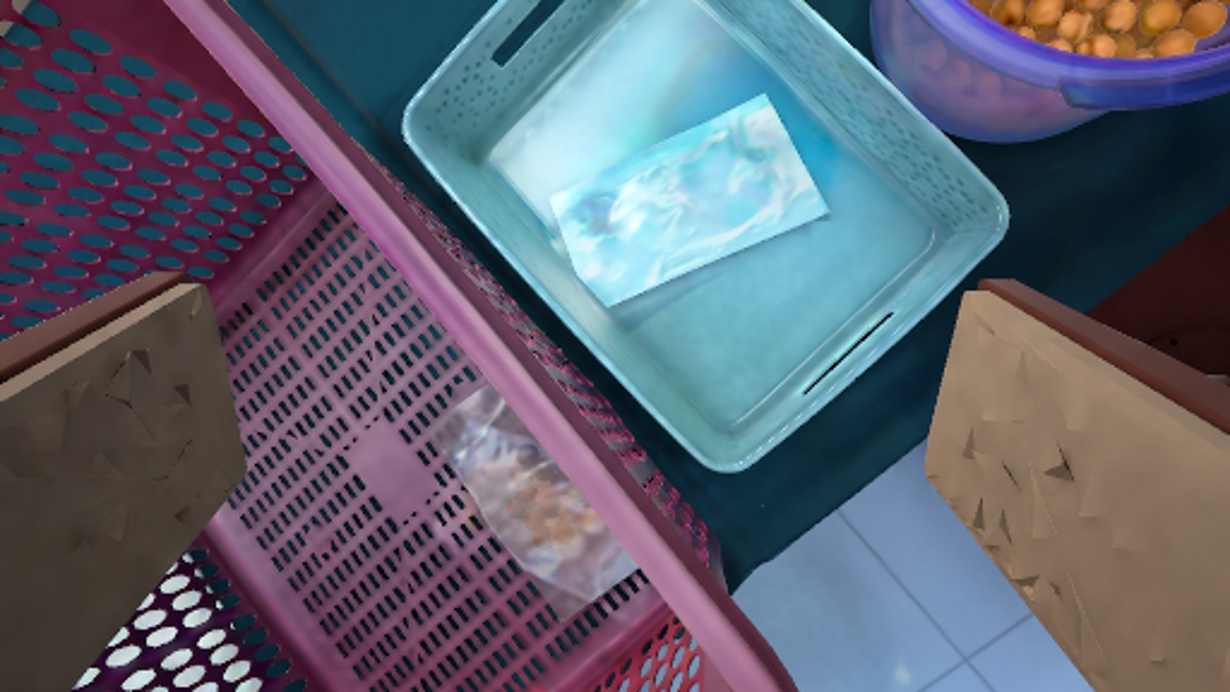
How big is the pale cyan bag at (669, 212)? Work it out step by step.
Real size ≈ 17.3 cm
Opposite edges: (572, 259), (797, 152)
Size in pixels = √((797 - 572)² + (259 - 152)²) = 249 px
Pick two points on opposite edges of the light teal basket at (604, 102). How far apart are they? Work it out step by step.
Real size ≈ 23.5 cm
Opposite edges: (555, 314), (838, 31)
Size in pixels = √((838 - 555)² + (314 - 31)²) = 400 px
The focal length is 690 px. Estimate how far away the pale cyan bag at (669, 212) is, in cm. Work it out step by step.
Depth = focal length × real size / size in pixels = 690 × 17.3 / 249 = 47.9 cm
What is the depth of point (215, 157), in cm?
59.7
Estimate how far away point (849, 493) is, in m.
0.466
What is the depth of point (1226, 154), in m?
0.417
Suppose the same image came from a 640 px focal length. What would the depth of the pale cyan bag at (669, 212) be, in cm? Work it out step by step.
Depth = focal length × real size / size in pixels = 640 × 17.3 / 249 = 44.5 cm
